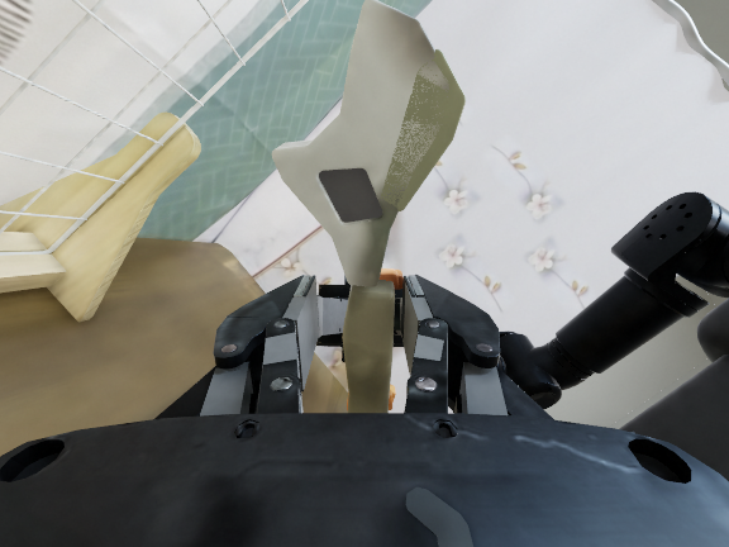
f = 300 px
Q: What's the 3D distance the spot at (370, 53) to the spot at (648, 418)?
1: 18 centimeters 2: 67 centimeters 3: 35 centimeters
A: 3
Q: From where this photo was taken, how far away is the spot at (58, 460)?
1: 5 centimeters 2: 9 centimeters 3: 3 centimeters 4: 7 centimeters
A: 3
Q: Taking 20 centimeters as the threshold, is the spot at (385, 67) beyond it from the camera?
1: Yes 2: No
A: 2
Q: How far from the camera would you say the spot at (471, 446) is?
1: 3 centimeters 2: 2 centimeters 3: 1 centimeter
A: 1
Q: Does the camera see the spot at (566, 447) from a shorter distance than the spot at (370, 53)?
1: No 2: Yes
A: 2
